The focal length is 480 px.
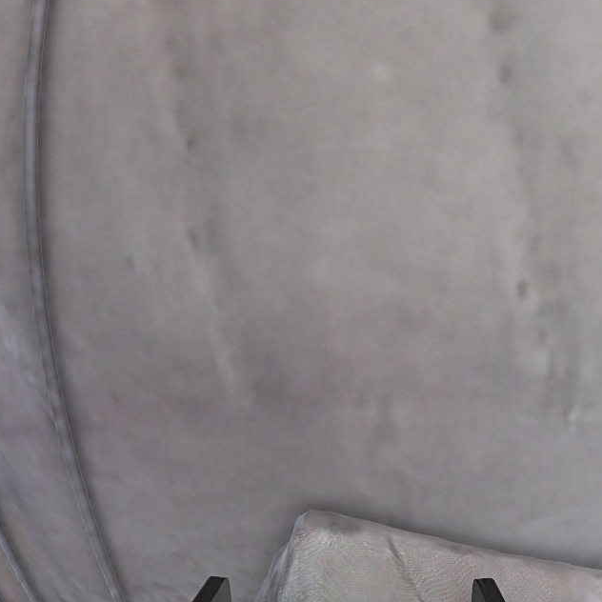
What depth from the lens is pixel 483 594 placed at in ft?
0.391

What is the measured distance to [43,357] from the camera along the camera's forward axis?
0.603ft

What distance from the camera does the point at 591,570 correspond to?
0.178 meters

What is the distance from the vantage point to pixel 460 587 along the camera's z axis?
6.05 inches

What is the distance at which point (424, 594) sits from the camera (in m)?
0.148

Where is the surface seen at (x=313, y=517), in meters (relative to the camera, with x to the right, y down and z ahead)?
(0.003, 0.087, 0.181)

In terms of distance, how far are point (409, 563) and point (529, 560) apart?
0.064 m

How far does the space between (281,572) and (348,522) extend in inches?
1.39

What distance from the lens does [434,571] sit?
6.32 inches

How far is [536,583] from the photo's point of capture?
0.162m

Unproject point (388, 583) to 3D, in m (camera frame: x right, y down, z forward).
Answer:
(0.029, 0.102, 0.151)

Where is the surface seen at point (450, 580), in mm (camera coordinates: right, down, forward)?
(54, 108, 157)

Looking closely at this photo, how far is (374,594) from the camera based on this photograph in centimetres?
14.4

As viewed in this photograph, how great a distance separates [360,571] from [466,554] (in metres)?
0.052

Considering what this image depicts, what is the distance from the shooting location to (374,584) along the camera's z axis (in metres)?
0.148
